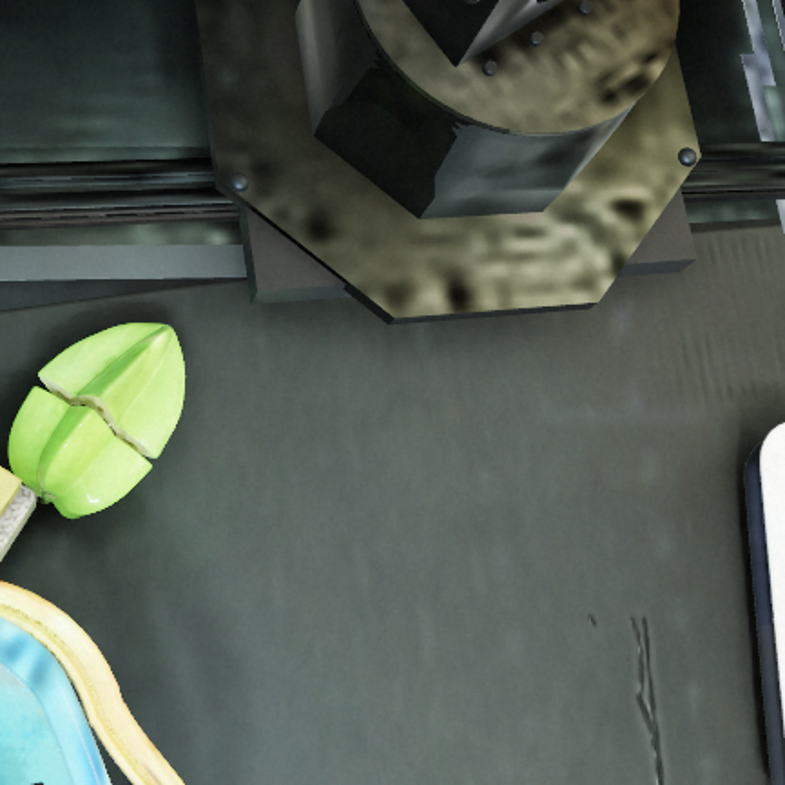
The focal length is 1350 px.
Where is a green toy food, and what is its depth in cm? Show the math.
Pixel: (64, 466)
Edge pixels: (18, 410), (115, 501)
Size in pixels = sqrt((115 - 18)^2 + (501 - 410)^2) = 133 px
Real size: about 4.7 cm
Distance from the camera = focal length * real size / size in pixels = 1350 * 4.7 / 133 = 47.7 cm
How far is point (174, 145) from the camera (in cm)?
54.8
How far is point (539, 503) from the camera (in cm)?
53.8
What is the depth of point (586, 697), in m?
0.519
